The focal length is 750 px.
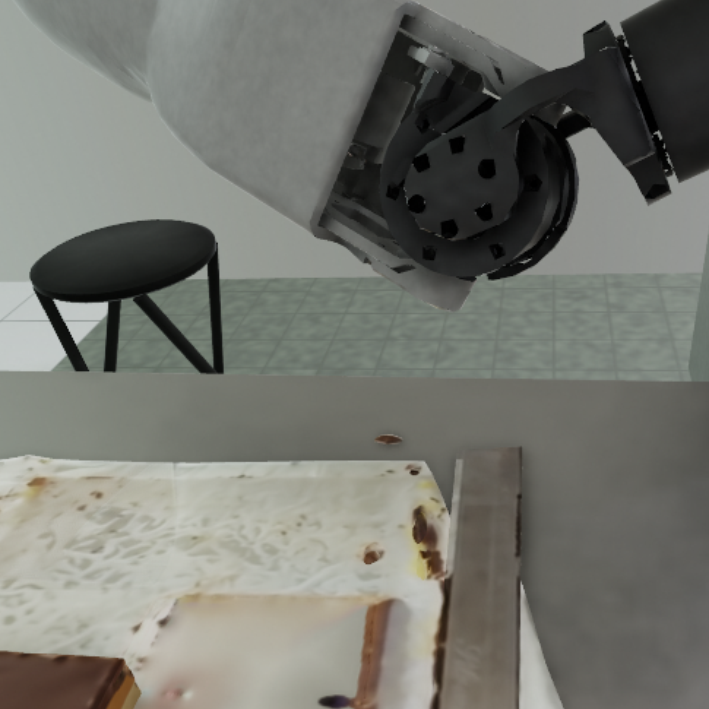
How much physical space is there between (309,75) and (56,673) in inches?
10.12

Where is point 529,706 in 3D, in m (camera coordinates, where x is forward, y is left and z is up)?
(0.288, -0.071, -0.143)

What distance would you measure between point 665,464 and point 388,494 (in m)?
0.16

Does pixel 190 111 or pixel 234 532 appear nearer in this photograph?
pixel 190 111

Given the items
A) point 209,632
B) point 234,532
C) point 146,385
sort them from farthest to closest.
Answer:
point 146,385
point 234,532
point 209,632

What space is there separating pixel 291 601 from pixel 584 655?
0.14 metres

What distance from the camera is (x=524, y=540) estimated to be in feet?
1.22

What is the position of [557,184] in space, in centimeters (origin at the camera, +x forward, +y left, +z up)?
(28.4, -7.7, 6.3)

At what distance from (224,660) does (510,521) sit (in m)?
0.16

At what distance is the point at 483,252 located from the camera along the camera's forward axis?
0.27 meters

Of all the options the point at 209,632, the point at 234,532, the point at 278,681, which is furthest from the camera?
the point at 234,532

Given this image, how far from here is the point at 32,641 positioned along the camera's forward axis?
0.36m

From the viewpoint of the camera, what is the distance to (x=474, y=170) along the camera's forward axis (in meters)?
0.25

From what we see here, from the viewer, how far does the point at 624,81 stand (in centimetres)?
23.2

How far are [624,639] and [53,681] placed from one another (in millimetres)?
240

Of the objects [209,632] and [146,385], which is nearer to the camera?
[209,632]

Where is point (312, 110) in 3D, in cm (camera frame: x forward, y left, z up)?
(29.4, 1.5, 9.0)

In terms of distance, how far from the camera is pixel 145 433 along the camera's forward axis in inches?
19.76

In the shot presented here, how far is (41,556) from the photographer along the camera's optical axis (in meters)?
0.41

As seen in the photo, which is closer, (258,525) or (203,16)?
(203,16)

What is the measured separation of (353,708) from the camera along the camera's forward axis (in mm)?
300

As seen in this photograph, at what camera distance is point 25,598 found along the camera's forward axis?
0.38 metres

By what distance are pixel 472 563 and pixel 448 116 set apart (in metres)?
0.21
